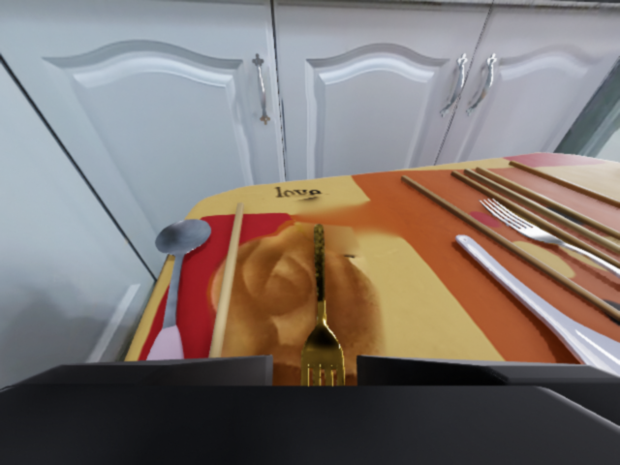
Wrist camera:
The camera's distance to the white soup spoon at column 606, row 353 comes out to 103 mm.
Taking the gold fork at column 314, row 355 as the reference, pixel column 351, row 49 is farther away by 318 mm.
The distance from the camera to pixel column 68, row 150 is 438 mm.
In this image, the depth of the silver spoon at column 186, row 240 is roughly 178 mm.
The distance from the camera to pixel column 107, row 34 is 352 mm.
